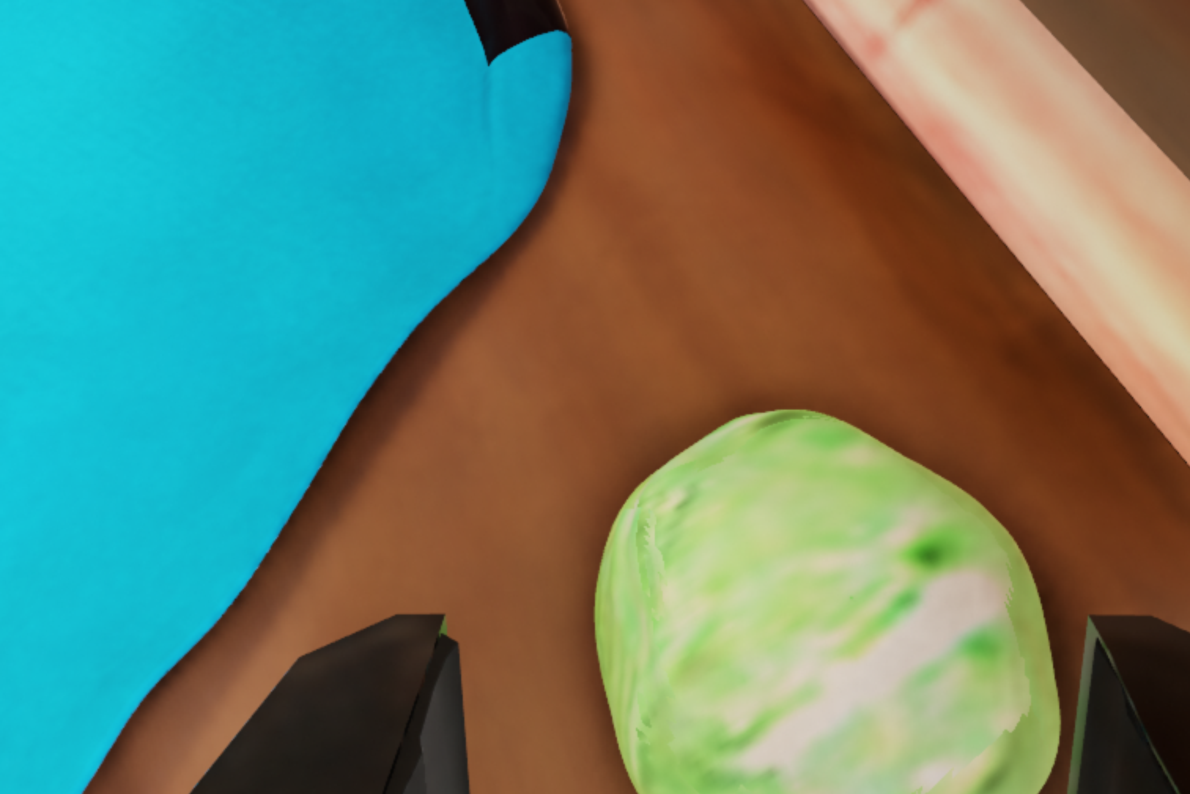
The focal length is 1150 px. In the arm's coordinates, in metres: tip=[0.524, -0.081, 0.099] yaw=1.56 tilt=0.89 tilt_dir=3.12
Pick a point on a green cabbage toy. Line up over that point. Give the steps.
Green cabbage toy: at (817, 558)
Spot straight below the gripper: (742, 781)
Offset right in the picture ≈ 0.009 m
Offset up in the picture ≈ 0.022 m
Picture right, in the arm's axes = (cos(yaw), sin(yaw)) = (cos(1.56), sin(1.56)) = (0.011, 1.000)
Picture up, in the arm's axes = (-sin(yaw), cos(yaw)) = (-1.000, 0.011)
Move = offset right × picture right + offset up × picture up = 0.009 × (0.011, 1.000) + 0.022 × (-1.000, 0.011) = (-0.022, 0.009) m
Goal = tip + move = (0.524, -0.081) + (-0.022, 0.009) = (0.502, -0.072) m
Distance to move = √((-0.022)² + 0.009²) = 0.024 m
Already lined up (within 0.02 m)? 0.024 ≥ 0.02, so no
